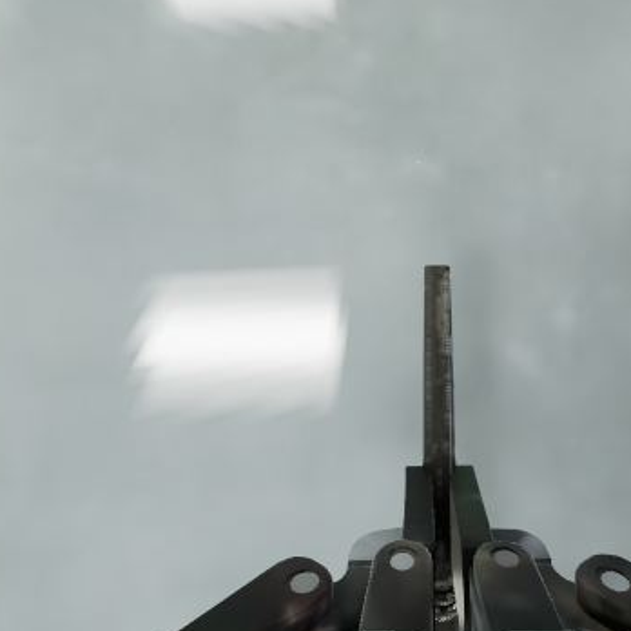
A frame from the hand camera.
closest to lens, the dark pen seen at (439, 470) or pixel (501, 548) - Pixel (501, 548).
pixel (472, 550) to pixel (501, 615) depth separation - 22 millimeters.
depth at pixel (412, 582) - 95 millimeters.
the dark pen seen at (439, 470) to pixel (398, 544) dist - 35 millimeters.
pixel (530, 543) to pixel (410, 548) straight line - 29 millimeters.
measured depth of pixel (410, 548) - 104 millimeters.
